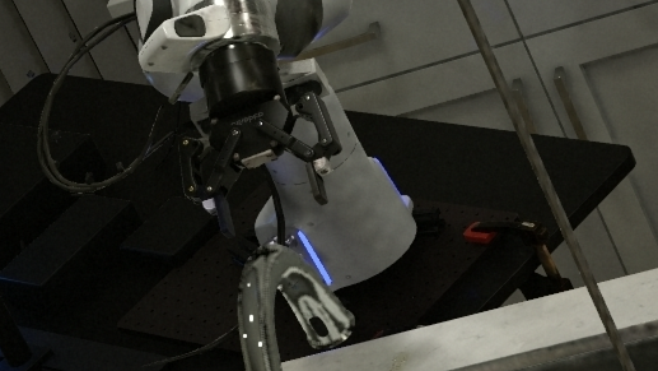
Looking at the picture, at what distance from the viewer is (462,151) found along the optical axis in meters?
3.879

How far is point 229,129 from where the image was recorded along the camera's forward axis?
2886 millimetres

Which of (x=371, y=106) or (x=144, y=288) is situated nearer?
(x=144, y=288)

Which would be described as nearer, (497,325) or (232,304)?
(497,325)

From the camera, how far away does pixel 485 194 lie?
3.768 m

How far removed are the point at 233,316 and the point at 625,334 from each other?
0.732 metres

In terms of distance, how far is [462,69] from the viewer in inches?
171.79

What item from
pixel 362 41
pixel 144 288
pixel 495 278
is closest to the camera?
pixel 495 278

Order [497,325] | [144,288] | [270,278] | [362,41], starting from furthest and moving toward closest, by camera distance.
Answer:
1. [362,41]
2. [144,288]
3. [497,325]
4. [270,278]

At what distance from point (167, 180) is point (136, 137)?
0.537 feet

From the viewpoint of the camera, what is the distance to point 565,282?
362.0cm

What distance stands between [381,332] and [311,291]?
73.7cm

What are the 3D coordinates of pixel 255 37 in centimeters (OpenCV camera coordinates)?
(-6.9, -13.8, 289.2)

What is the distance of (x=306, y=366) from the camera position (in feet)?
10.971

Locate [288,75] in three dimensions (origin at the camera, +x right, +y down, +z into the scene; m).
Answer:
(-0.039, -0.104, 2.958)

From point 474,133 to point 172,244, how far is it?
40.6 cm

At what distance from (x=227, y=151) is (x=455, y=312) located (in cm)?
76.5

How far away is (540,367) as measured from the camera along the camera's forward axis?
3195 mm

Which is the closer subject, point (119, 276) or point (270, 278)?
point (270, 278)

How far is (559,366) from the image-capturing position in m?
3.189

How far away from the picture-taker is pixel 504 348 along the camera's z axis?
3.212m

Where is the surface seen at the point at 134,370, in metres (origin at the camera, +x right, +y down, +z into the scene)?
(-0.236, 0.223, 3.750)

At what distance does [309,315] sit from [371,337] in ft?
2.454
